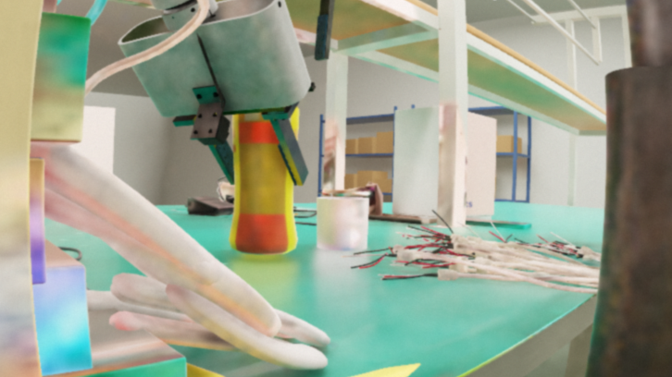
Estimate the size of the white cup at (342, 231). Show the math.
True size: about 6.3 cm
Edges: (342, 196), (342, 251)
Size in pixels = 251 - 196 = 55 px
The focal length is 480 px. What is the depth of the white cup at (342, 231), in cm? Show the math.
Depth = focal length * true size / size in pixels = 480 * 6.3 / 55 = 55.0 cm
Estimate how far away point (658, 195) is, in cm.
12.1
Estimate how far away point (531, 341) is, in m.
0.275
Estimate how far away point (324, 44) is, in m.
0.525
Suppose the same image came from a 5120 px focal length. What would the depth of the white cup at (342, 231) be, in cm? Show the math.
Depth = focal length * true size / size in pixels = 5120 * 6.3 / 55 = 586.5 cm
